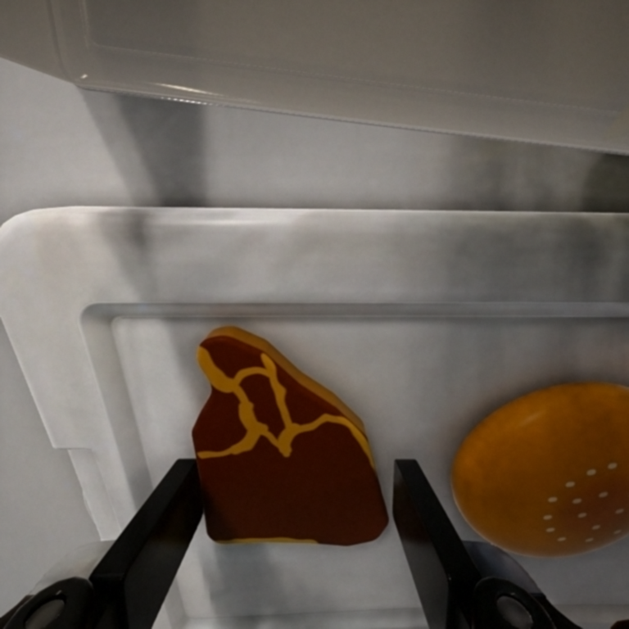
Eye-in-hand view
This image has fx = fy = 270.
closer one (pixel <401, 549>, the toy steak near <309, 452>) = toy steak near <309, 452>
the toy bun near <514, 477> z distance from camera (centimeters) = 8
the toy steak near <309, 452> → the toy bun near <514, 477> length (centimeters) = 6
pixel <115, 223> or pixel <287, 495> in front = pixel <115, 223>
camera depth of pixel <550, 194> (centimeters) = 7
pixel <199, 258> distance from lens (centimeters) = 7
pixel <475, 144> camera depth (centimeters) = 7
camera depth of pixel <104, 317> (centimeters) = 7
